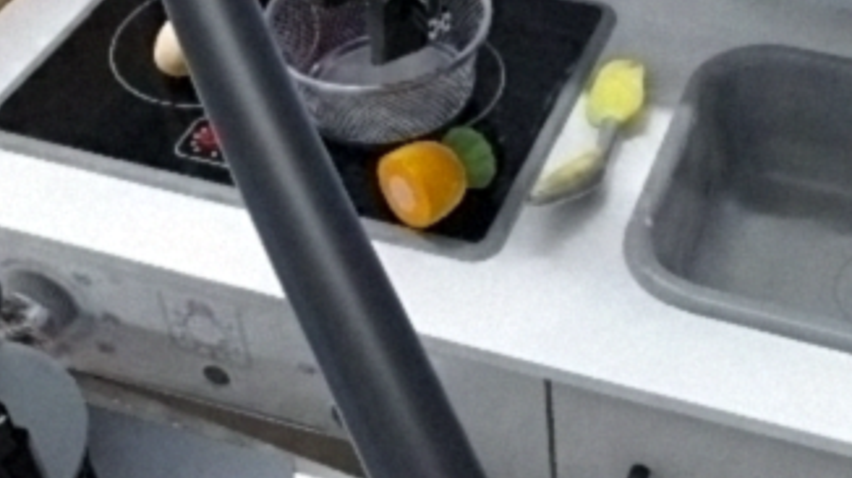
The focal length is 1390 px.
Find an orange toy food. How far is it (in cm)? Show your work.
Position in the image: (406, 186)
Endpoints: (387, 200), (491, 148)
Span in the image = sqrt((491 - 387)**2 + (200 - 148)**2) = 116 px
Real span ~ 5.3 cm
Depth = focal length * real span / span in the image = 1390 * 5.3 / 116 = 63.5 cm
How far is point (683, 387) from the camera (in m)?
0.571
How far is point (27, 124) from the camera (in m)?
0.682
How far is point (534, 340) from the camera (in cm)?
58.8
